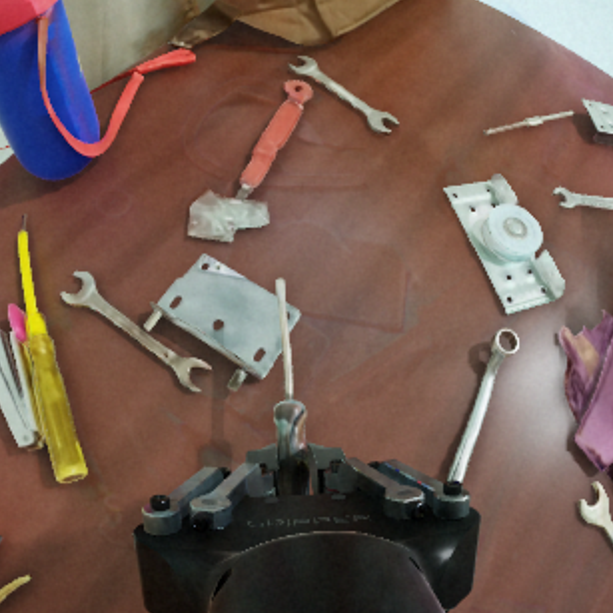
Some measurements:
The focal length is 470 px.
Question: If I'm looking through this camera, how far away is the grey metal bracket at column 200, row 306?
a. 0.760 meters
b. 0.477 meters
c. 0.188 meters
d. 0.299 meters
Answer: d

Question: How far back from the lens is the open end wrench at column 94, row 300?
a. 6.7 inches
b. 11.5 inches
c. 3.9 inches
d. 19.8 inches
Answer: b

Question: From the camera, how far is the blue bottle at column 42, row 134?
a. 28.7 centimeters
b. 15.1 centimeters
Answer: a

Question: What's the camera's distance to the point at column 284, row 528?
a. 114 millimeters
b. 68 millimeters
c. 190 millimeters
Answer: a

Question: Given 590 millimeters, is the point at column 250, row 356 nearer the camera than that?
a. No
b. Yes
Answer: b

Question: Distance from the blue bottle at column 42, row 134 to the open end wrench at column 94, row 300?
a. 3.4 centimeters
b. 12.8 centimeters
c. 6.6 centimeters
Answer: b

